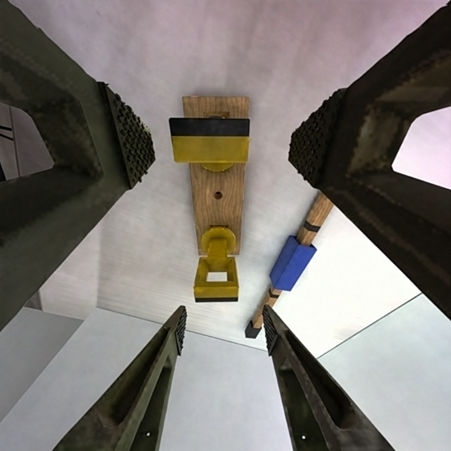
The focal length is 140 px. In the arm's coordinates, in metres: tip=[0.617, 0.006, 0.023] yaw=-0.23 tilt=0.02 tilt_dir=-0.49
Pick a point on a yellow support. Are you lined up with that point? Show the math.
Yellow support: at (206, 291)
Going straight down, the gripper lands at: (224, 298)
Offset right in the picture: about -0.014 m
Offset up in the picture: about 0.009 m
Picture right, in the arm's axes = (cos(yaw), sin(yaw)) = (cos(-0.23), sin(-0.23)) = (0.974, -0.228)
Picture up, in the arm's axes = (-sin(yaw), cos(yaw)) = (0.228, 0.974)
Move = offset right * picture right + offset up * picture up = -0.014 * (0.974, -0.228) + 0.009 * (0.228, 0.974) = (-0.012, 0.012) m
Target = tip + move = (0.617, 0.006) + (-0.012, 0.012) = (0.605, 0.018) m
Length of the move = sqrt((-0.012)^2 + 0.012^2) = 0.017 m
Lined up (within 0.02 m)? 0.017 < 0.02, so yes
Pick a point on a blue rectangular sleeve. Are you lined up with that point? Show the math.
Blue rectangular sleeve: at (285, 268)
Going straight down, the gripper lands at: (224, 298)
Offset right in the picture: about 0.098 m
Offset up in the picture: about -0.060 m, after correcting for the viewing angle (in raw pixels, the point is above the landing spot)
Picture right, in the arm's axes = (cos(yaw), sin(yaw)) = (cos(-0.23), sin(-0.23)) = (0.974, -0.228)
Picture up, in the arm's axes = (-sin(yaw), cos(yaw)) = (0.228, 0.974)
Move = offset right * picture right + offset up * picture up = 0.098 * (0.974, -0.228) + (-0.060) * (0.228, 0.974) = (0.082, -0.081) m
Target = tip + move = (0.617, 0.006) + (0.082, -0.081) = (0.699, -0.075) m
Length of the move = sqrt(0.082^2 + (-0.081)^2) = 0.115 m
Lined up (within 0.02 m)? 0.115 >= 0.02, so no
